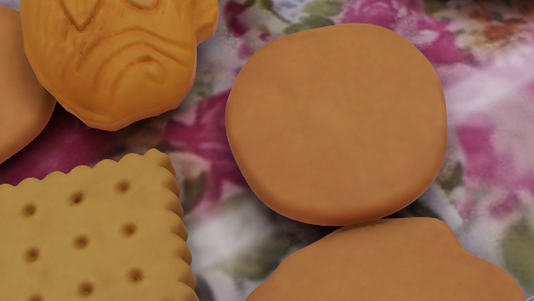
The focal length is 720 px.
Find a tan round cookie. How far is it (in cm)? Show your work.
Pixel: (313, 94)
Edge pixels: (230, 145), (445, 105)
Size in the image = sqrt((445 - 230)^2 + (145 - 105)^2) = 219 px
Physical size ≈ 4.0 cm
Depth = focal length * physical size / size in the image = 720 * 4.0 / 219 = 13.2 cm
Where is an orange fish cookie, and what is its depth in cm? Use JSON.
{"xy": [116, 67], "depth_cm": 12.9}
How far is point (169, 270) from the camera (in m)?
0.118
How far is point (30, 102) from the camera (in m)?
0.136
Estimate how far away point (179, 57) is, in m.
0.134
